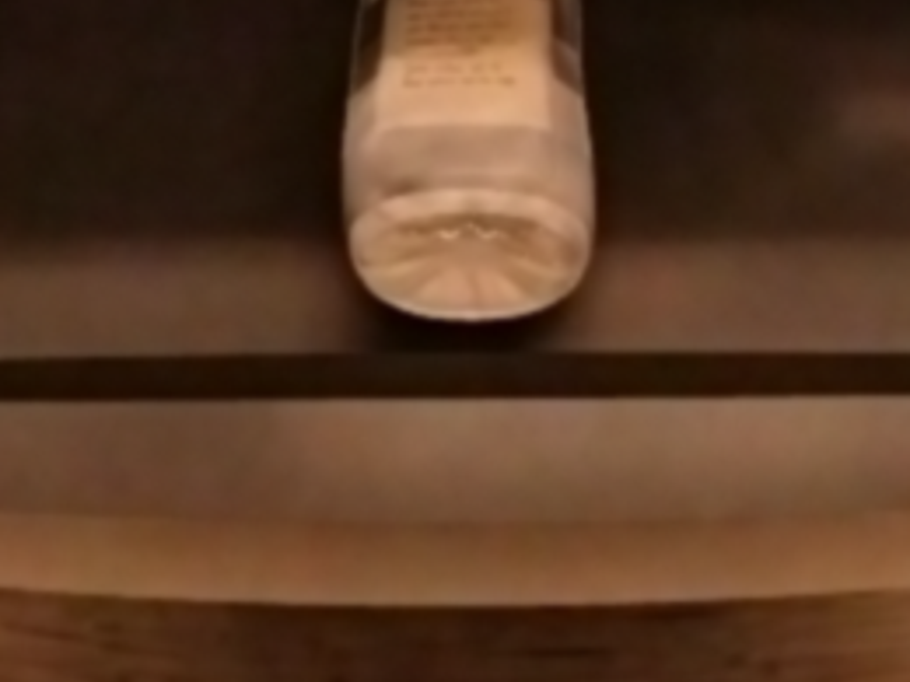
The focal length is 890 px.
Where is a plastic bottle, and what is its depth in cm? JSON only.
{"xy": [467, 183], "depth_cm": 18.7}
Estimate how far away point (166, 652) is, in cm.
38.4
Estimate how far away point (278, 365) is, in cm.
15.8
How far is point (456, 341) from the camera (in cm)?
24.4
